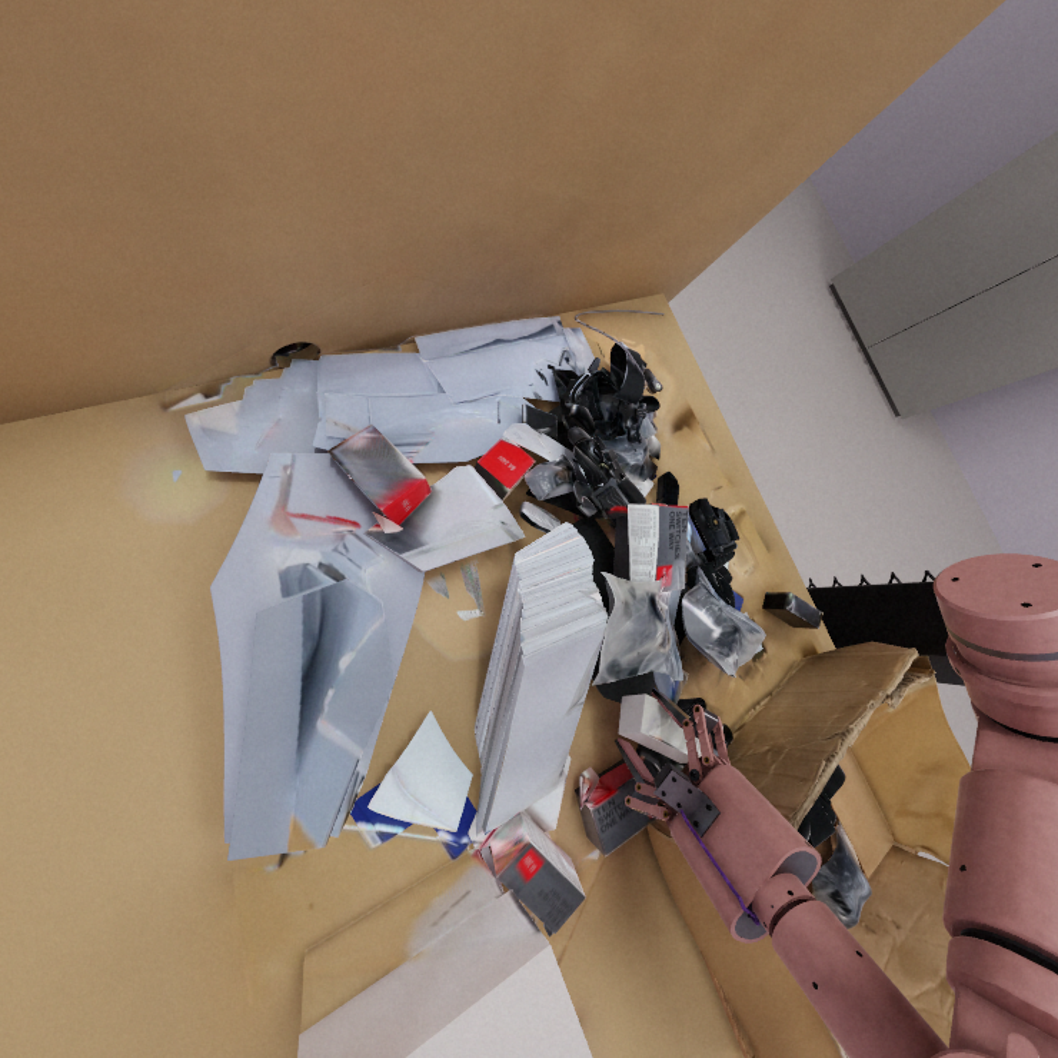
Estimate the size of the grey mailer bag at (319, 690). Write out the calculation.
Real size ≈ 24.2 cm
Opposite edges: (301, 850), (332, 584)
Size in pixels = √((332 - 301)² + (850 - 584)²) = 268 px
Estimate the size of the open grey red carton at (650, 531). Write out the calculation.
Real size ≈ 8.5 cm
Opposite edges: (649, 581), (652, 503)
Size in pixels = √((652 - 649)² + (581 - 503)²) = 78 px
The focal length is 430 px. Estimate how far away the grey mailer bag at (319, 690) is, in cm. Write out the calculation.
Distance from the camera = focal length · real size / size in pixels = 430 · 24.2 / 268 = 38.8 cm
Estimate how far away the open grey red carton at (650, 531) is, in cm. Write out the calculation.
Distance from the camera = focal length · real size / size in pixels = 430 · 8.5 / 78 = 46.9 cm
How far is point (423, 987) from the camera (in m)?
0.33
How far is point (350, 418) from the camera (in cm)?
48.4
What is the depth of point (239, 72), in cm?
23.3
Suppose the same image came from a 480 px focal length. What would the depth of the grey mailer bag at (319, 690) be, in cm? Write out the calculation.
Distance from the camera = focal length · real size / size in pixels = 480 · 24.2 / 268 = 43.3 cm
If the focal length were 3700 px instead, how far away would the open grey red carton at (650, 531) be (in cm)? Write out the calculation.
Distance from the camera = focal length · real size / size in pixels = 3700 · 8.5 / 78 = 403.2 cm
